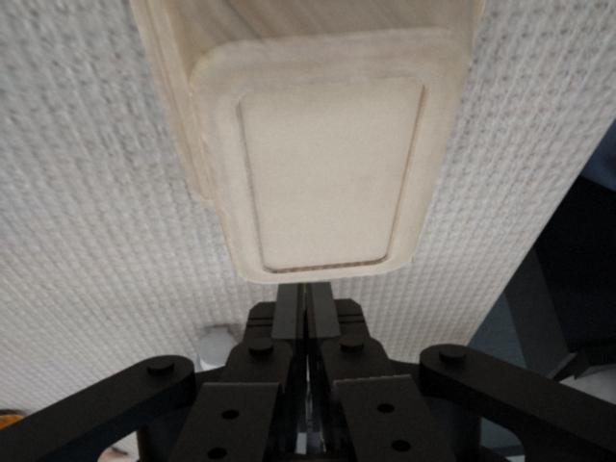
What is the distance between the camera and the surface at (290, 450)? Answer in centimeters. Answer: Looks like 11.7 centimeters.
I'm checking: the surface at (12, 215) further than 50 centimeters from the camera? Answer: No.
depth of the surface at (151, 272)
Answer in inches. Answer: Around 14.9 inches.
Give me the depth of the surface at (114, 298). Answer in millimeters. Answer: It's roughly 406 millimeters from the lens.
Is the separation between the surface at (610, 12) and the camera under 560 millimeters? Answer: Yes.
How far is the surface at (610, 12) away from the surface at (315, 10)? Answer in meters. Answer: Estimated: 0.136 meters.
